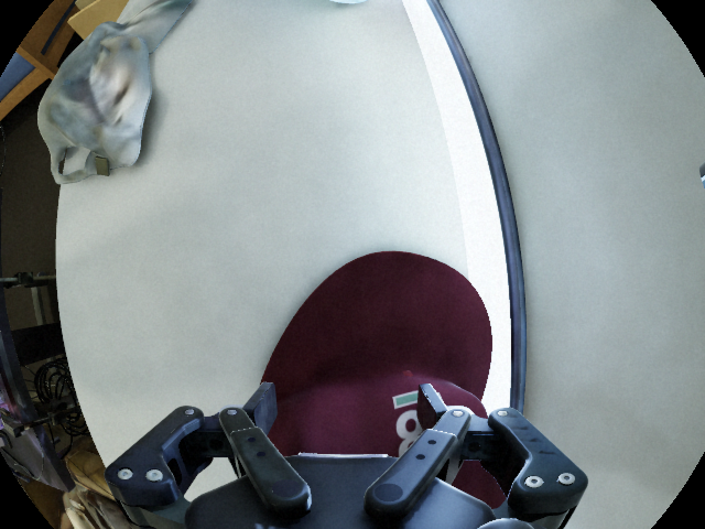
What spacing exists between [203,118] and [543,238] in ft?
0.834

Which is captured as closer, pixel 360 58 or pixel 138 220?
pixel 138 220

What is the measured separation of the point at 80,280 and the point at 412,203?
0.295 m

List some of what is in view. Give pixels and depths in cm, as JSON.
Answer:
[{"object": "grey cap", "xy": [117, 98], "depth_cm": 15.6}]

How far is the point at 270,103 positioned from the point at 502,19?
17.7cm

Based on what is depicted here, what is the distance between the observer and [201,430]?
86 mm

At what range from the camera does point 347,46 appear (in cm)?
19.0

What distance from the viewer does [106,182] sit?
166 mm

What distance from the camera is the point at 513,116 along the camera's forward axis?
130 mm

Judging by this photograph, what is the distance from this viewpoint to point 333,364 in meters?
0.170

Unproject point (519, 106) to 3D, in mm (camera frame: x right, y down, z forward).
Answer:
(98, -93, 122)

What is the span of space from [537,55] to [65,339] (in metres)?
0.428

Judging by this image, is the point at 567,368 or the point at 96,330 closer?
the point at 567,368

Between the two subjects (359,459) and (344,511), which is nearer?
(344,511)

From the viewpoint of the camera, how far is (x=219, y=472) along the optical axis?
0.169 m

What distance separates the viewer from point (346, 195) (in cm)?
18.6

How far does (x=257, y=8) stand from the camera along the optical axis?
0.183 meters

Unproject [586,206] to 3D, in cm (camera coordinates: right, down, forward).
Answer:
(11.0, -2.7, 9.4)
